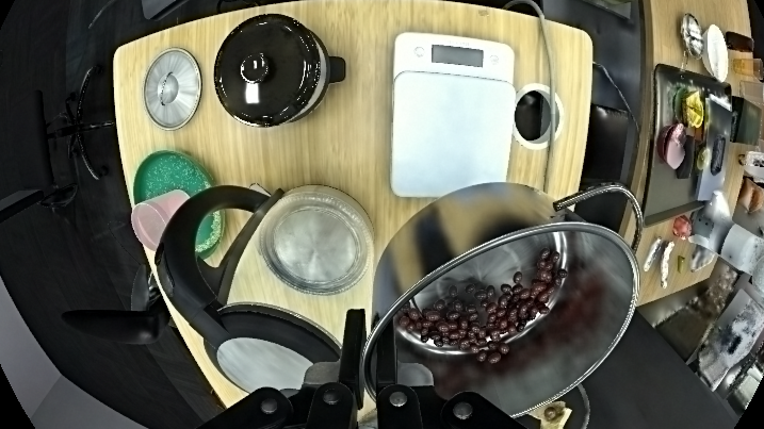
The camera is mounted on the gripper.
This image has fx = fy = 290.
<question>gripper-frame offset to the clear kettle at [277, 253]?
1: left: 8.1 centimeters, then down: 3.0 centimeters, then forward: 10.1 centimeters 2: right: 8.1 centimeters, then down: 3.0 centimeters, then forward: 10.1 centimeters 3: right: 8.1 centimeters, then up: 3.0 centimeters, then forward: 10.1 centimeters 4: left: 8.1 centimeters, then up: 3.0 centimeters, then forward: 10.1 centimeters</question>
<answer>1</answer>
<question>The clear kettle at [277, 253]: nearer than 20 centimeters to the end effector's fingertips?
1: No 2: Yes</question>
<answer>2</answer>
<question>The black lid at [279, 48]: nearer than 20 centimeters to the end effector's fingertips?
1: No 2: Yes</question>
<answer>1</answer>
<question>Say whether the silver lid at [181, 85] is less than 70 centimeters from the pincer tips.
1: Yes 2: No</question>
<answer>1</answer>
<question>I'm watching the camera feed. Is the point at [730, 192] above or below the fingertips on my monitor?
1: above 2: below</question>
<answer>1</answer>
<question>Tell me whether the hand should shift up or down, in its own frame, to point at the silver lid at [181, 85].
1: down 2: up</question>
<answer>2</answer>
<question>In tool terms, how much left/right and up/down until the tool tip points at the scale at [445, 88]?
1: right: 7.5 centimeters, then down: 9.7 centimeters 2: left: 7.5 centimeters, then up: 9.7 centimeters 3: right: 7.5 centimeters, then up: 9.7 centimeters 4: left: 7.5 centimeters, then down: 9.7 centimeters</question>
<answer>3</answer>
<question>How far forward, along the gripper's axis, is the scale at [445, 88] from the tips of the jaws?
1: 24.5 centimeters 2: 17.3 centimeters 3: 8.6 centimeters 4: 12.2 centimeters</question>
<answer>1</answer>
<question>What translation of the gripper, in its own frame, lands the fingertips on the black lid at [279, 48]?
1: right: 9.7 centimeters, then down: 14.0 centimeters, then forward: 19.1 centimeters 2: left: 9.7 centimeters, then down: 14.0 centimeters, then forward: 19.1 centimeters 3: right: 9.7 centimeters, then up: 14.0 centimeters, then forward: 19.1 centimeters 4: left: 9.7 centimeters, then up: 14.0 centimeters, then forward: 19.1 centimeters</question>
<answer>4</answer>
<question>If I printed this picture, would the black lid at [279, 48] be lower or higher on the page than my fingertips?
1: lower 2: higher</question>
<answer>2</answer>
